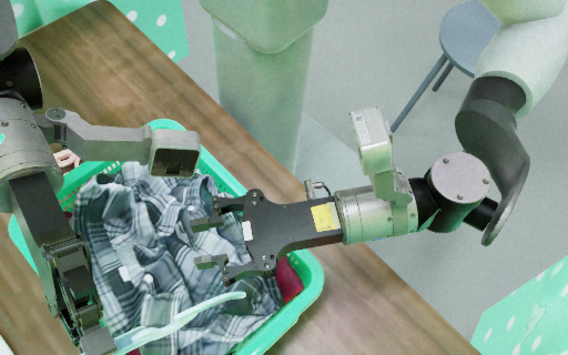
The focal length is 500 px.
(1) Work out how far the blue folding hanger at x=129, y=337 is from the camera's viewpoint. I need it in centimetres.
Solution: 34.8 centimetres
(2) In this photo, does the spot at x=138, y=175 lie less than 100 centimetres from the point the shot was taken from?
Solution: yes
(3) Relative to the camera, is the green plastic basket at x=312, y=267 nearer than the spot at x=340, y=83?
Solution: yes
